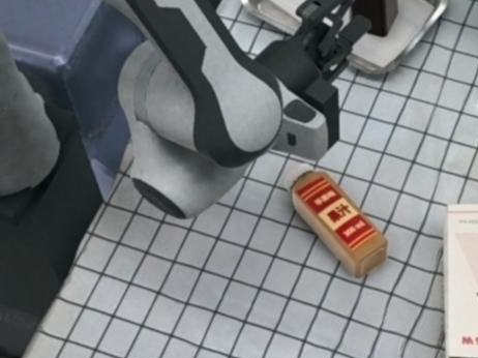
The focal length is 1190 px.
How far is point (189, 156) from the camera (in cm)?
118.7
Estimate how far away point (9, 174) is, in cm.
147.1
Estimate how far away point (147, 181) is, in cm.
117.9
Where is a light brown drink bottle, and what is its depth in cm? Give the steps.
Pixel: (308, 192)
Edge pixels: (300, 177), (377, 265)
Size in pixels = sqrt((377 - 300)^2 + (265 - 177)^2) = 117 px
Physical size: about 14.4 cm
Distance = focal length * physical size / size in pixels = 1190 * 14.4 / 117 = 146.5 cm
